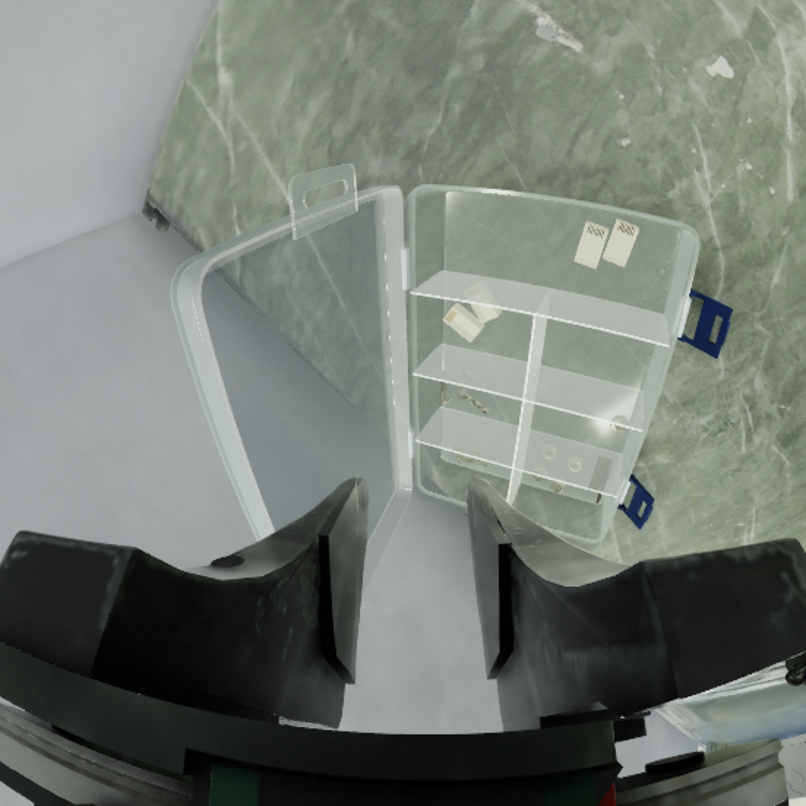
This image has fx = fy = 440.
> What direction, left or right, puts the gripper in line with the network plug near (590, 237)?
Right
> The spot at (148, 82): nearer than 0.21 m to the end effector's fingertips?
No
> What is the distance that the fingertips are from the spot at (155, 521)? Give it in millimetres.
202 mm
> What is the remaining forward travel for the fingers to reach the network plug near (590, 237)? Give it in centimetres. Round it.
11 cm
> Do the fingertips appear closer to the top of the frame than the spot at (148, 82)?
No
